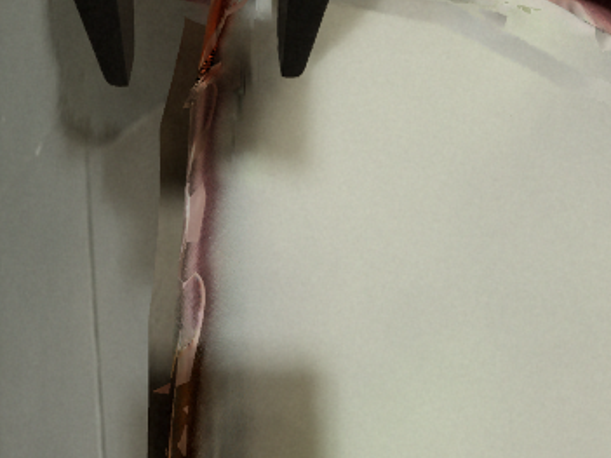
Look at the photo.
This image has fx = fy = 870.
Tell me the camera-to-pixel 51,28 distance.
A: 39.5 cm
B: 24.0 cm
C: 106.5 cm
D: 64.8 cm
A
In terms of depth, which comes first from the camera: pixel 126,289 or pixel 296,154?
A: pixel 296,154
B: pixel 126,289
A
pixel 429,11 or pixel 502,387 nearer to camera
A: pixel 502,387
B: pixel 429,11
A
